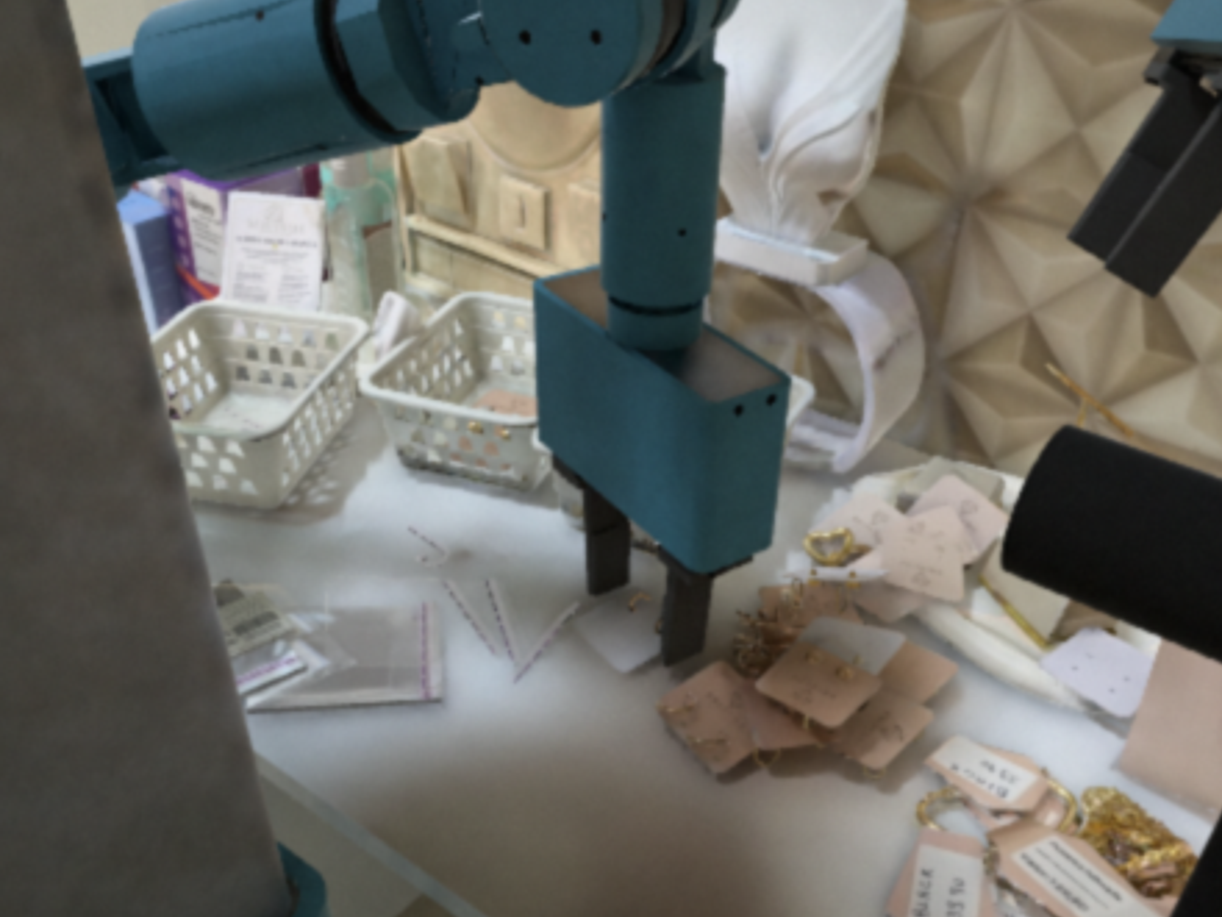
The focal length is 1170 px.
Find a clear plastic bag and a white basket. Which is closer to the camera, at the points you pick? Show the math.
Clear plastic bag: at (365, 629), depth ≈ 59.1 cm
White basket: at (251, 473), depth ≈ 67.0 cm
Comparison: 59.1 < 67.0
Closer to the camera: clear plastic bag
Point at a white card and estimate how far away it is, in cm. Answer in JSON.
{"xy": [615, 637], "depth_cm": 61.3}
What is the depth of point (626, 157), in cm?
44.9
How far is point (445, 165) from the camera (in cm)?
85.9
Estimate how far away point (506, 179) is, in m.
0.843
